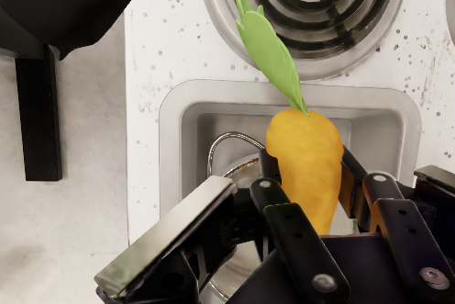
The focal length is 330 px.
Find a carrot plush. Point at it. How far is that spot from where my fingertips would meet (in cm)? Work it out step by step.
Where the fingertips would meet: pixel (302, 161), depth ≈ 17.4 cm
Carrot plush: pixel (296, 134), depth ≈ 14.9 cm
Ahead = object depth - fingertip depth = 14.9 - 17.4 = -2.5 cm
Right of the fingertips ≈ -0.6 cm
Down from the fingertips ≈ -1.1 cm
Straight-line distance = √(ahead² + right² + down²) = √((-2.5)² + (-0.6)² + (-1.1)²) = 2.8 cm
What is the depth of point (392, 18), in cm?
21.6
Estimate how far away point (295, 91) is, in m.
0.15
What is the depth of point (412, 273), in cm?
7.8
